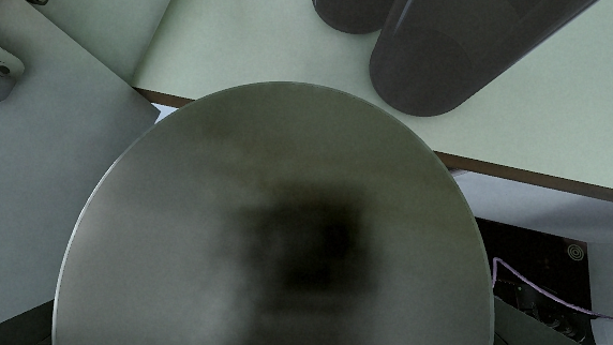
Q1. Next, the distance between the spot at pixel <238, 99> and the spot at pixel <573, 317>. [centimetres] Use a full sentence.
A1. Taking depth into account, the spot at pixel <238, 99> and the spot at pixel <573, 317> are 72.6 cm apart.

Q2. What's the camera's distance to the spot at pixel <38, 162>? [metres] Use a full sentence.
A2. Along the camera's viewing axis, the spot at pixel <38, 162> is 0.111 m out.

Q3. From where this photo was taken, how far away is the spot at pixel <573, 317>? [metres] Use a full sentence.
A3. Looking through the camera, the spot at pixel <573, 317> is about 0.409 m away.

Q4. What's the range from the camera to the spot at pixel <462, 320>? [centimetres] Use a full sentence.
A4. The spot at pixel <462, 320> lies at roughly 3.4 cm from the camera.

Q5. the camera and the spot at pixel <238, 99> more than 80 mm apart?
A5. no

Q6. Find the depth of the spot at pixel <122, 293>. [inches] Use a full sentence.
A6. Along the camera's viewing axis, the spot at pixel <122, 293> is 1.3 in out.

